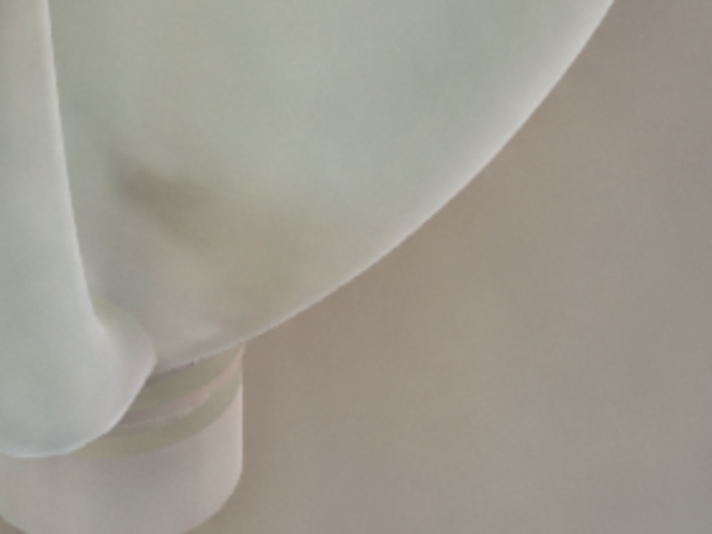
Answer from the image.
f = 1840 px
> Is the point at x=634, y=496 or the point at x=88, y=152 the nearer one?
The point at x=88, y=152
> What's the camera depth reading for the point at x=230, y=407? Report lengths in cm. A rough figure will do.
Approx. 26 cm
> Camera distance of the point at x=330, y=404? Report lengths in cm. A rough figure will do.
Approx. 31 cm
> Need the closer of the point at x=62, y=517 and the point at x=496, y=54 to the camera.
The point at x=496, y=54
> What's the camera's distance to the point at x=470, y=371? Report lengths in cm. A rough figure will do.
Approx. 31 cm
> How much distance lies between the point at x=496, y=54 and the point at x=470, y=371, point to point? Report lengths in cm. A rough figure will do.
Approx. 12 cm
